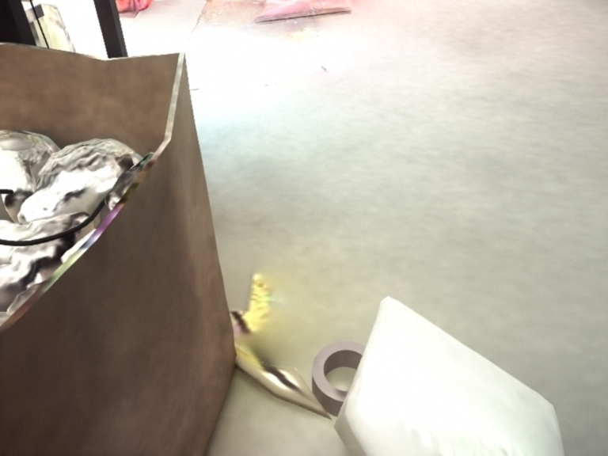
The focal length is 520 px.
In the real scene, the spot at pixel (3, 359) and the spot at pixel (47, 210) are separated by 0.277 m, point to point.
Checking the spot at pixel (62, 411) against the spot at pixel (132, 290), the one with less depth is the spot at pixel (62, 411).
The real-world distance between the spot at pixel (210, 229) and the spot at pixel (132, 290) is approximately 0.252 m.
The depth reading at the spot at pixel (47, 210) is 0.533 m.
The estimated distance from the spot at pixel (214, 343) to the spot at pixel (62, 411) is 0.376 m.
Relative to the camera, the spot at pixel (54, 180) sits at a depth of 0.556 m.
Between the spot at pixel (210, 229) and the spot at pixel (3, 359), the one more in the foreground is the spot at pixel (3, 359).
